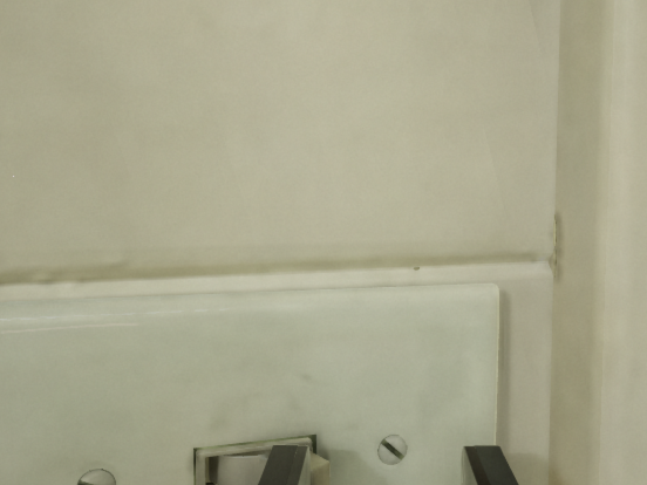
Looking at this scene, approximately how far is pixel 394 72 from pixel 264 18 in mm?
30

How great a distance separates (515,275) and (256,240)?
0.205 ft

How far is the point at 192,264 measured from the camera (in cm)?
12.8

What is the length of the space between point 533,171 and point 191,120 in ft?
0.259

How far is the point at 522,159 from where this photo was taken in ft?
0.476

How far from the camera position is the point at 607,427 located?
13.5cm

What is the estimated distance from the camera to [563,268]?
0.478ft

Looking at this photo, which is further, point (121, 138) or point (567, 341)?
point (567, 341)

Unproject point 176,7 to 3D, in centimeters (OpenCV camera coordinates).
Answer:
(-2.8, -4.5, 12.4)

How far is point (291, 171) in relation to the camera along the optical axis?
0.432 feet

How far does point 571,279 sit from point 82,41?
115mm

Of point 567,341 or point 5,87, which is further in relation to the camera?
point 567,341

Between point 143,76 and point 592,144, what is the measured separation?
9.5cm

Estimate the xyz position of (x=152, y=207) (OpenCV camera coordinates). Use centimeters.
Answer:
(-3.3, -0.7, 12.6)

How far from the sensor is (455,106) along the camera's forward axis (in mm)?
140

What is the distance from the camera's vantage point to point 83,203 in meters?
0.123

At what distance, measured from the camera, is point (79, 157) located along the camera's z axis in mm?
122

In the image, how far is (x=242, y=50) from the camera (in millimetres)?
128

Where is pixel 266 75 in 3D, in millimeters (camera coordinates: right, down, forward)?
(-11, -34, 129)

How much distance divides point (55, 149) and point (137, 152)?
1.4cm
